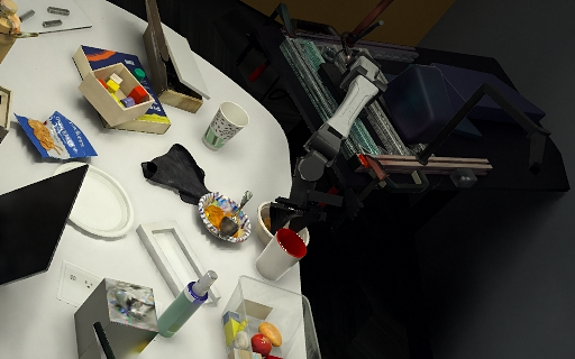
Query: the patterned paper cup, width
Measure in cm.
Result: 7 cm
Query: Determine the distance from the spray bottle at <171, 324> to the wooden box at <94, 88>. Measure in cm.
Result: 66 cm
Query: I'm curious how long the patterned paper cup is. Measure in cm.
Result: 14 cm
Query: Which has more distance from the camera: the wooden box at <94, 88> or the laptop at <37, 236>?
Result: the wooden box
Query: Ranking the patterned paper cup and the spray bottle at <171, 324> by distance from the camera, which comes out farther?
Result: the patterned paper cup
